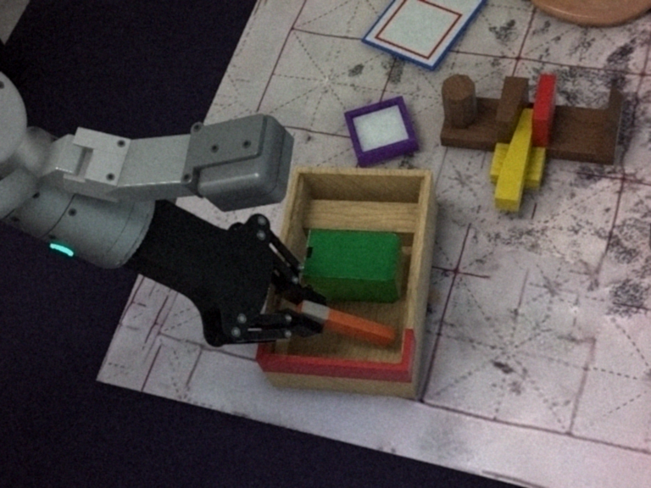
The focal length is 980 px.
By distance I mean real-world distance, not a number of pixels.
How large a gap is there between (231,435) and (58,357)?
0.158m

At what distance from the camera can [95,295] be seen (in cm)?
77.3

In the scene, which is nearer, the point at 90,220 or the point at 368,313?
the point at 90,220

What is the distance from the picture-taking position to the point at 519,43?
2.679 feet

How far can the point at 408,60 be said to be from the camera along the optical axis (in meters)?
0.825

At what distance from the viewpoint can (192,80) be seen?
867mm

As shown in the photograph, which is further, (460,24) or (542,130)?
(460,24)

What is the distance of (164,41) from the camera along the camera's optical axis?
2.940ft

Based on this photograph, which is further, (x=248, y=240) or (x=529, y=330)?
(x=529, y=330)

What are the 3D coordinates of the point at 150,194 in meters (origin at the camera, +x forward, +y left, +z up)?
(0.520, 0.093, 0.026)

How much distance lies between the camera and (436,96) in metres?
0.806

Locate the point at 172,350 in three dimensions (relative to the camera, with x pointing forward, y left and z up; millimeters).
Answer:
(734, 115, -80)

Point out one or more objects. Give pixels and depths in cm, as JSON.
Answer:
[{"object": "yellow block", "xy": [516, 174], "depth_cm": 71.7}, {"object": "red block", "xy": [545, 124], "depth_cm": 71.7}, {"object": "green block", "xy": [335, 256], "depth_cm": 69.5}, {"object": "orange bar", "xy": [365, 329], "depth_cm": 66.4}]

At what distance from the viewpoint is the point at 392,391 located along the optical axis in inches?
26.45

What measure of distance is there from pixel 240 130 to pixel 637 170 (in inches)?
14.46

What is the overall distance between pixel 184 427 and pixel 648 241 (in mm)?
362

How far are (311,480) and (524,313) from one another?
190 mm

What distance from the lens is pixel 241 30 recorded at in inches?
34.84
